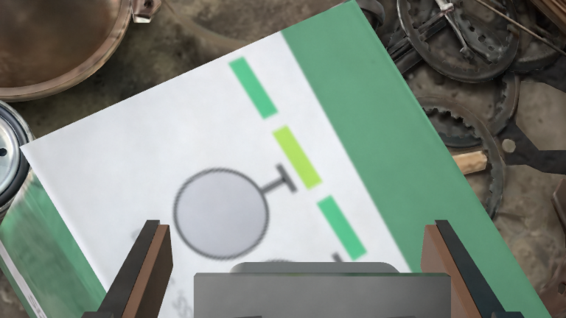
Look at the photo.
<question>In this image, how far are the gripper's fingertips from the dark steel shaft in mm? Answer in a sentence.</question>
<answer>I'd put it at 279 mm.</answer>
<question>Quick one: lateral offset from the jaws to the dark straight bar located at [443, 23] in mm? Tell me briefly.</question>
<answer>120 mm to the right, roughly.</answer>
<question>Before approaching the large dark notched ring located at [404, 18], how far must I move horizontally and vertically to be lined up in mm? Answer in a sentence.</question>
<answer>The offset is 86 mm to the right and 18 mm up.</answer>
